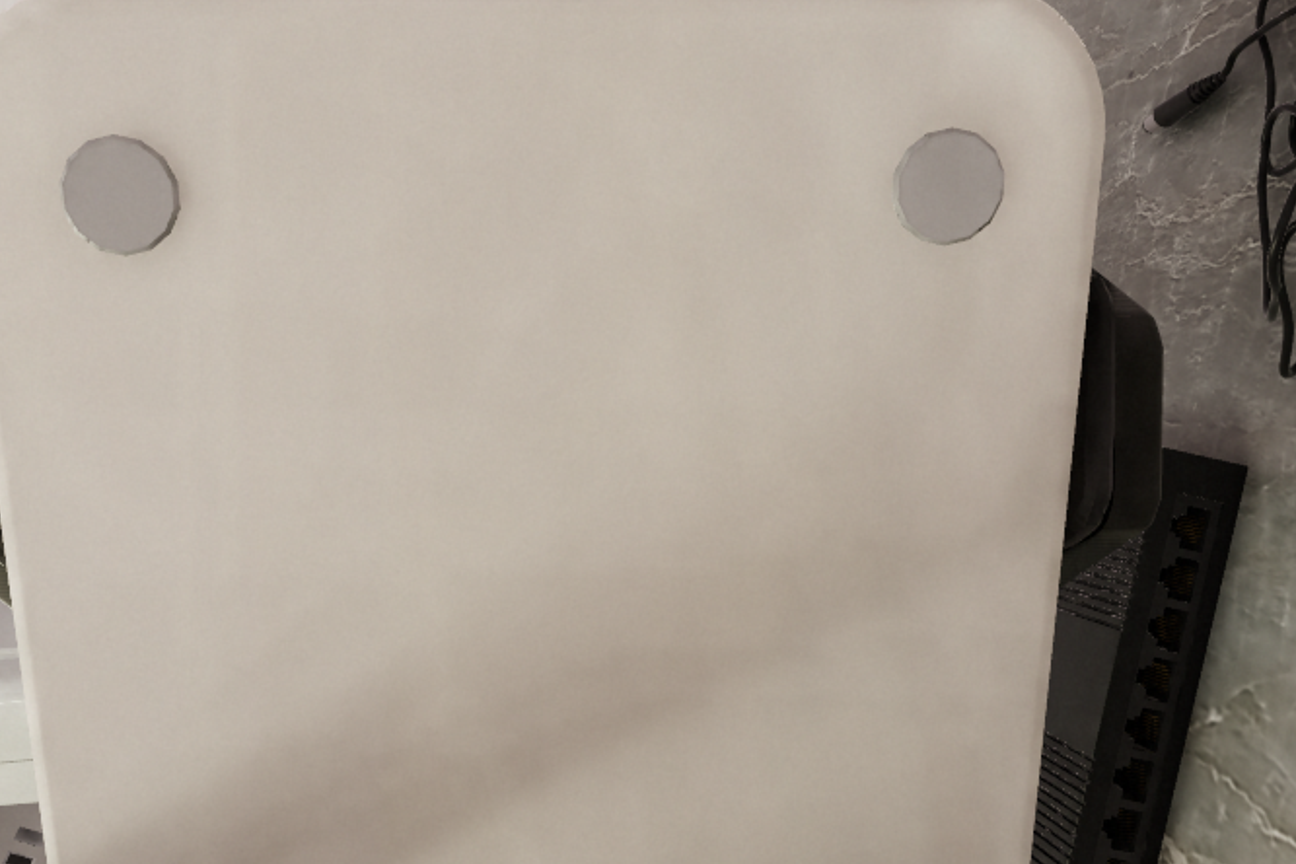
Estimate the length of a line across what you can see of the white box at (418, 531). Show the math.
Actual size ≈ 6.8 cm
Opposite edges: (2, 531), (1064, 531)
Size in the image = 1064 - 2 = 1062 px
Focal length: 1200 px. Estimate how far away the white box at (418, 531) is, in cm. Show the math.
Distance from the camera = focal length · actual size / size in the image = 1200 · 6.8 / 1062 = 7.7 cm
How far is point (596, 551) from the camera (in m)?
0.078
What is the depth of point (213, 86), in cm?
6.9
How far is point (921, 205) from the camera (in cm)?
7.2
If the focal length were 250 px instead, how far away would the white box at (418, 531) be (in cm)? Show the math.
Distance from the camera = focal length · actual size / size in the image = 250 · 6.8 / 1062 = 1.6 cm
